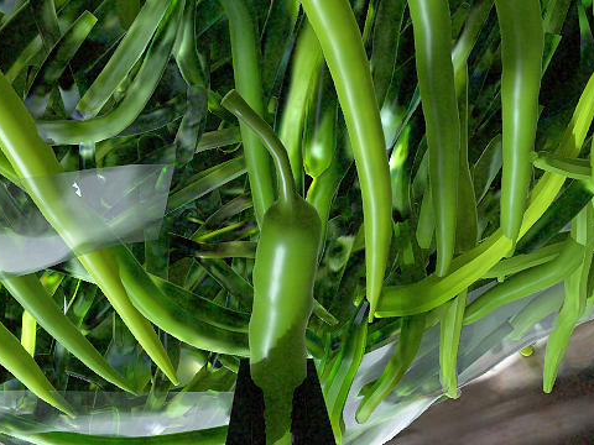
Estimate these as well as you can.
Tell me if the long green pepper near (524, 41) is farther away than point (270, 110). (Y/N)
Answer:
N.
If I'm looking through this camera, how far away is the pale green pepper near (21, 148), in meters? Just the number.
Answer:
0.185
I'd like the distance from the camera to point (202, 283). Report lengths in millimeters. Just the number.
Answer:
305
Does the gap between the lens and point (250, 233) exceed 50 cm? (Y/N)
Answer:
N.
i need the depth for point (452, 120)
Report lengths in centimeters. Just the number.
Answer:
20.8
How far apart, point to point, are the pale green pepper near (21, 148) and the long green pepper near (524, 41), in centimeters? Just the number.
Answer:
15.6
